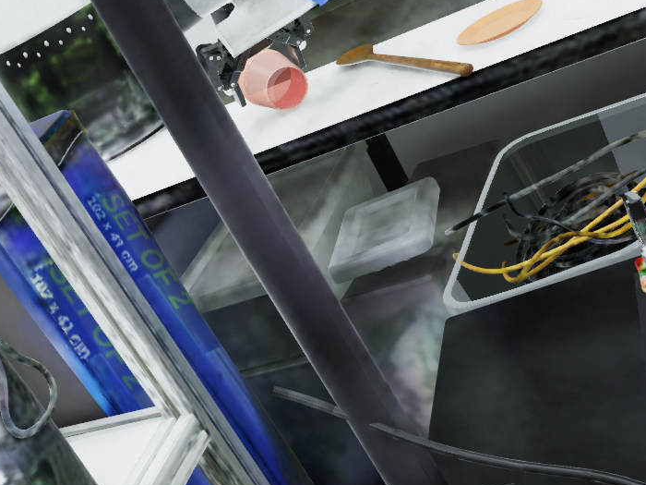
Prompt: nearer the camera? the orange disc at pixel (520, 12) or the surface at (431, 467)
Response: the surface at (431, 467)

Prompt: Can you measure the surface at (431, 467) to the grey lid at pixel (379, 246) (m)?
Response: about 0.79 m

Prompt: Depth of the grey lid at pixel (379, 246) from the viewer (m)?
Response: about 1.35 m

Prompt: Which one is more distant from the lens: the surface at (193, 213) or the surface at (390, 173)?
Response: the surface at (390, 173)

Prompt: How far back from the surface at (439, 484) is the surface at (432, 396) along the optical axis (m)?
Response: about 0.84 m

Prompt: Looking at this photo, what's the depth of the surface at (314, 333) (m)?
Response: about 0.53 m

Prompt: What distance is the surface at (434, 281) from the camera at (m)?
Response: about 1.29 m

